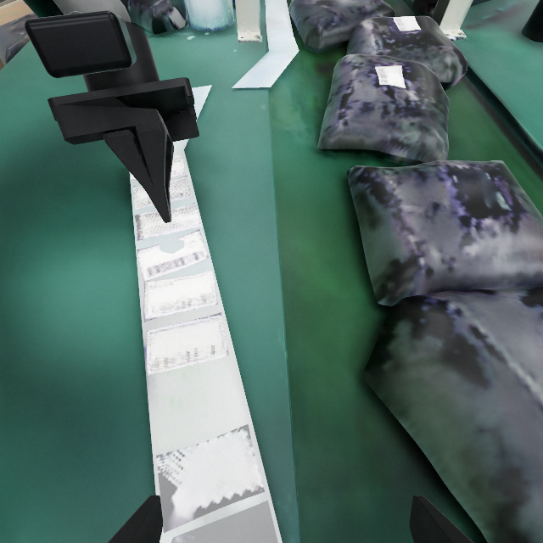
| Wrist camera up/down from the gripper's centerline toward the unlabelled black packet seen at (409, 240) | up |
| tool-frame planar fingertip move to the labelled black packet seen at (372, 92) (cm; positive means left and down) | [-11.9, -23.2] |
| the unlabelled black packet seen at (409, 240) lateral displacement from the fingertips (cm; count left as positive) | -11.1 |
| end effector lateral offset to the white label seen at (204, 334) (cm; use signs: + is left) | 5.5 |
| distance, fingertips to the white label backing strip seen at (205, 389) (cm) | 10.8 |
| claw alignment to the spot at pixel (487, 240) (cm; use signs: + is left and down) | [-16.8, -7.0] |
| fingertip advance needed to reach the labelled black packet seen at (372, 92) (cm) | 31.8 |
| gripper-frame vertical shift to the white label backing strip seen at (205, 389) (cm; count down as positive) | 2.3 |
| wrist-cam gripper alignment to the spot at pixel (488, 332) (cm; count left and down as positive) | [-13.7, -1.7] |
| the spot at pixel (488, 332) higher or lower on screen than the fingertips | higher |
